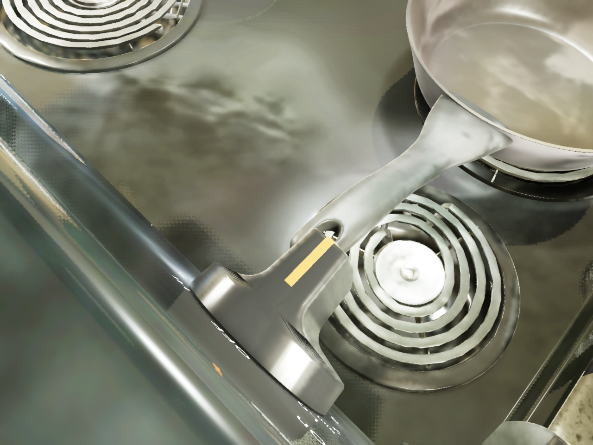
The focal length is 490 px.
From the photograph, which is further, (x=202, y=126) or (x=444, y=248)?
(x=202, y=126)

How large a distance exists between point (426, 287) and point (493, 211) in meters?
0.11

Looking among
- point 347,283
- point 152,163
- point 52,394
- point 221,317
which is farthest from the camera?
point 152,163

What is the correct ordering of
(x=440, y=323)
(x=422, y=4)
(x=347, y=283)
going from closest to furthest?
(x=347, y=283)
(x=440, y=323)
(x=422, y=4)

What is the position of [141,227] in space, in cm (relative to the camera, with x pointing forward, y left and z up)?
(17.6, 5.5, -0.2)

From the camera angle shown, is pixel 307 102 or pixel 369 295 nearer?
pixel 369 295

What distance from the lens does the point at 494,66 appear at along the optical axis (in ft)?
1.67

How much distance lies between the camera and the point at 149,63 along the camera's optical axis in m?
0.50

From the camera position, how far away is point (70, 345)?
7.5cm

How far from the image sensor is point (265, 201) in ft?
1.41

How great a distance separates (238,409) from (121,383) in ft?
0.06

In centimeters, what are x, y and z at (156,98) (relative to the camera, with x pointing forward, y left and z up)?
(47.9, 13.5, 12.0)

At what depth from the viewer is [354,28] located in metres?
0.55

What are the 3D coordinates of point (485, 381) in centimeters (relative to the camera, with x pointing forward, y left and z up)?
(36.6, -14.0, -11.7)

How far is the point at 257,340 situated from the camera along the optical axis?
0.392 feet

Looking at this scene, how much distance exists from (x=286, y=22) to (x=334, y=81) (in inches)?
3.87

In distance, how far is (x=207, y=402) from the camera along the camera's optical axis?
72 mm

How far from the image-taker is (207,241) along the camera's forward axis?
407mm

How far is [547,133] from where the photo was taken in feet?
1.54

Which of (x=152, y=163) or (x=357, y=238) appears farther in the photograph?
(x=152, y=163)

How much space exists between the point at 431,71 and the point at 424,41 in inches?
1.28

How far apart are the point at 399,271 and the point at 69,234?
1.094 ft

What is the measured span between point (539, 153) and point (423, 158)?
0.11m
